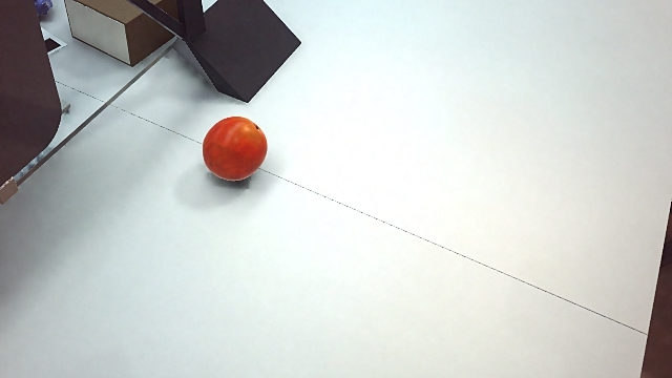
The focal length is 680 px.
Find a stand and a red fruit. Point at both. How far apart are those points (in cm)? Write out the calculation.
Stand: at (229, 34), depth ≈ 93.3 cm
Red fruit: at (238, 151), depth ≈ 77.5 cm
Offset across the image ≈ 17.3 cm
Depth offset = 93.3 - 77.5 = 15.8 cm
Straight-line distance = √(offset across the image² + depth offset²) = √(17.3² + 15.8²) = 23.4 cm
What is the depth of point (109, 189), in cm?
79.7
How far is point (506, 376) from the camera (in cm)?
68.9
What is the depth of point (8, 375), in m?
0.637
